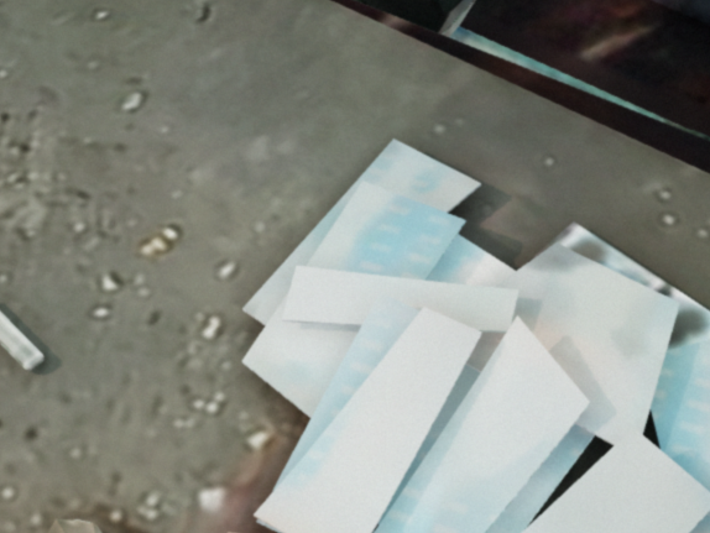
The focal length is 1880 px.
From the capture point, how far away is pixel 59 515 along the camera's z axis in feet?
1.09

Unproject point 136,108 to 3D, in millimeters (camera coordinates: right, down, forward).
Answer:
(-46, -33, 394)

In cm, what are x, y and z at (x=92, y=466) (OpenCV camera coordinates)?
(-4.7, 3.6, 34.0)

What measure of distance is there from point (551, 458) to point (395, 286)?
0.04 m

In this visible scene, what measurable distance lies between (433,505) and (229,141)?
0.330 feet

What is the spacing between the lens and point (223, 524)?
33.0 cm

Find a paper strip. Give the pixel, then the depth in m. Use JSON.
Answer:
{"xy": [522, 379], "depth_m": 0.331}

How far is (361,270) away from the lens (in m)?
0.35

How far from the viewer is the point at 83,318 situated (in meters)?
0.36

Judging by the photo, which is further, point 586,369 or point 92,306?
point 92,306

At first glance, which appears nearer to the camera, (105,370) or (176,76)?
(105,370)

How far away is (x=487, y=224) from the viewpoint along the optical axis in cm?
36.7

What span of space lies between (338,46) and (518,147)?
0.159 feet

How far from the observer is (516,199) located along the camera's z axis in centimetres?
37.0

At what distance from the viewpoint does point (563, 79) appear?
664 millimetres

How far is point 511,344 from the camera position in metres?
0.33

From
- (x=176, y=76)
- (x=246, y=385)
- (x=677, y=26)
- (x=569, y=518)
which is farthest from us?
(x=677, y=26)

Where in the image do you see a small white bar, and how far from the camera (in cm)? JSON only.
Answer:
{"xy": [24, 346], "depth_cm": 35.4}

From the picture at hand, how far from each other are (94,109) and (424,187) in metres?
0.07
